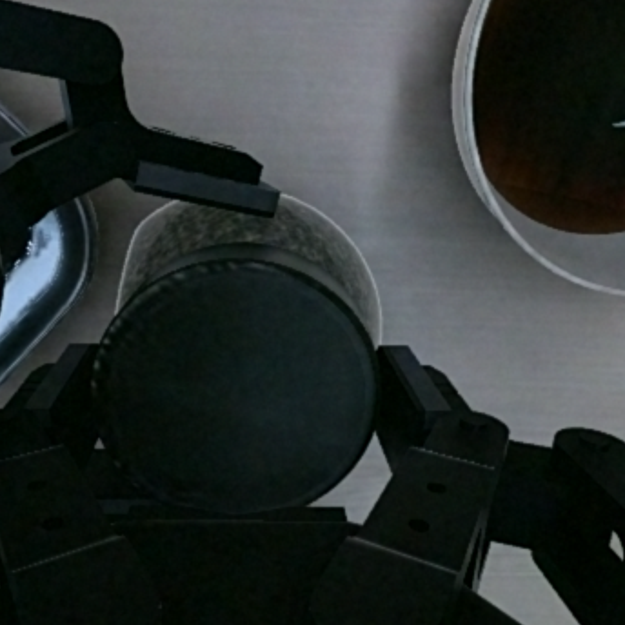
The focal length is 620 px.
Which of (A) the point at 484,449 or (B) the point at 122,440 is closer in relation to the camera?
(A) the point at 484,449

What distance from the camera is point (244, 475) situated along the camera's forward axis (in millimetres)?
147

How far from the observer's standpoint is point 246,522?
0.084 metres

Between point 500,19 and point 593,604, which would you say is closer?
point 593,604

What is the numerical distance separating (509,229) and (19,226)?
124 mm

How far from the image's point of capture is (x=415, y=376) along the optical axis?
0.134m

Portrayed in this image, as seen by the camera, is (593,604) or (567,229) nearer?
(593,604)

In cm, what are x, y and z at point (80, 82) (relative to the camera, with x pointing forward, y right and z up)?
(12.2, -4.7, 4.6)

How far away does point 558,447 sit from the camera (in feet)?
0.353

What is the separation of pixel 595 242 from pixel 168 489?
155mm

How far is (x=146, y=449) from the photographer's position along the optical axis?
0.142 meters

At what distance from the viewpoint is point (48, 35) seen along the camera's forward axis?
116mm

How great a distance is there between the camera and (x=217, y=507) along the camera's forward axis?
5.88 inches

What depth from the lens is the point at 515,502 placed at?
0.109 metres

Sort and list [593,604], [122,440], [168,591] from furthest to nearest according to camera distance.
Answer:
[122,440]
[593,604]
[168,591]

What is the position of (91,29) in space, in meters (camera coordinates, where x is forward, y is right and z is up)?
(0.119, -0.044, 0.055)

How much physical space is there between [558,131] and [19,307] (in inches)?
7.32

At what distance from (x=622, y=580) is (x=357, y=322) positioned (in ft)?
0.221

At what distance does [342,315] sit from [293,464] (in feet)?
0.127

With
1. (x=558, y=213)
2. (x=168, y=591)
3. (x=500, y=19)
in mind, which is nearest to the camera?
(x=168, y=591)

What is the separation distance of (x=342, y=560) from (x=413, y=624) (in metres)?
0.010

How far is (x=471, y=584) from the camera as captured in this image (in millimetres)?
92

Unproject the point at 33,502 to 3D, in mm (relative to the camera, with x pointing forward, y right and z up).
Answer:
(75, -35, -24)
